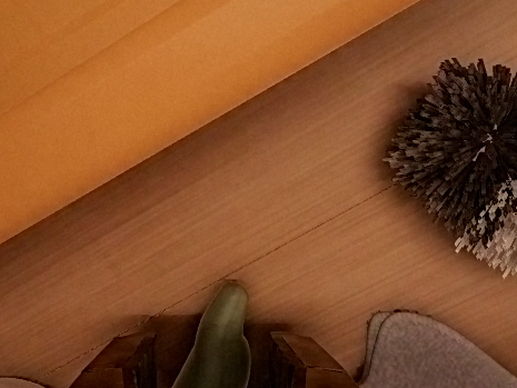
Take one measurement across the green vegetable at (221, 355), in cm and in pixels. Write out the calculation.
Real size ~ 2.4 cm
Edges: (194, 343), (250, 369)
Apparent size = sqrt((250 - 194)**2 + (369 - 343)**2) = 62 px
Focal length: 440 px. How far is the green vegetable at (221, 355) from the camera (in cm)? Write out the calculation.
Depth = focal length * real size / apparent size = 440 * 2.4 / 62 = 17.0 cm
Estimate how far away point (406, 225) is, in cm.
17.6
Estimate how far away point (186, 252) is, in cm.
18.7
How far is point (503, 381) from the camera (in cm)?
17.4
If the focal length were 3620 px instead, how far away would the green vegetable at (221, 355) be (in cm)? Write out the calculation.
Depth = focal length * real size / apparent size = 3620 * 2.4 / 62 = 140.1 cm
